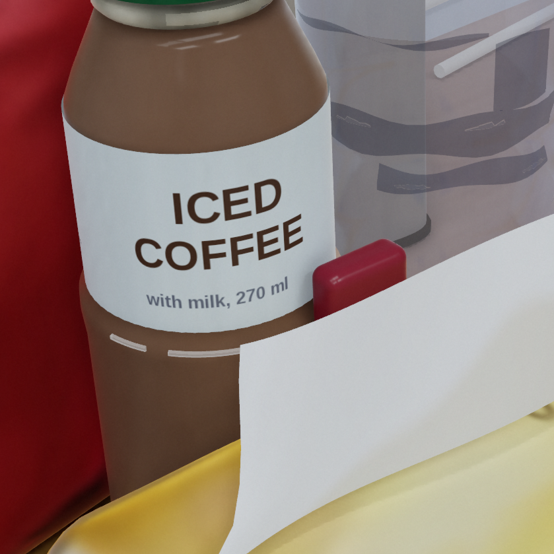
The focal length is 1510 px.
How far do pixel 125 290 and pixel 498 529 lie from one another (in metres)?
0.095

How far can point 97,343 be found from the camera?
337 mm

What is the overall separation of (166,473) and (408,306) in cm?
8.7

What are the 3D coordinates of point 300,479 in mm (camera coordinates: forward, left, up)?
(275, -4, -37)

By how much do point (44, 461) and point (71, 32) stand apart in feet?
0.339

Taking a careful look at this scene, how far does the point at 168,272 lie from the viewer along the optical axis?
0.314 metres

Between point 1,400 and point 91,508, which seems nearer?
point 1,400

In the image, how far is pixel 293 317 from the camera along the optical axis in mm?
326

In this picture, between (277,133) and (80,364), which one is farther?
(80,364)

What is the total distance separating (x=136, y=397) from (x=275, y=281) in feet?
0.141

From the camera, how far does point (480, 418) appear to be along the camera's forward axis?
11.44 inches

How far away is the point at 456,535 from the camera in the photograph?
0.278 metres

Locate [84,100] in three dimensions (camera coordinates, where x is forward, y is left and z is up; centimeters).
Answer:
(30.7, 3.9, 3.6)

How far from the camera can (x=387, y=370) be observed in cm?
28.1

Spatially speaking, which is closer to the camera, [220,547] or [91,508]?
[220,547]

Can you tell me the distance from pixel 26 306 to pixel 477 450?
0.373ft

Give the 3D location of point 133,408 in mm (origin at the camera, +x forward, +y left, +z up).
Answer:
(337, 32, -29)

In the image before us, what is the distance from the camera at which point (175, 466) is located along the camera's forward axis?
13.40 inches

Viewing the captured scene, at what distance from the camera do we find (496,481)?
292mm

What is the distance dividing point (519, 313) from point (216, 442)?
0.078 metres

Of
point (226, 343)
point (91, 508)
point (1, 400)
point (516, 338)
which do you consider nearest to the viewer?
point (516, 338)

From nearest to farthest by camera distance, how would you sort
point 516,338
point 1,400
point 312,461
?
point 312,461 → point 516,338 → point 1,400

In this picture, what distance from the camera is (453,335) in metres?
0.288
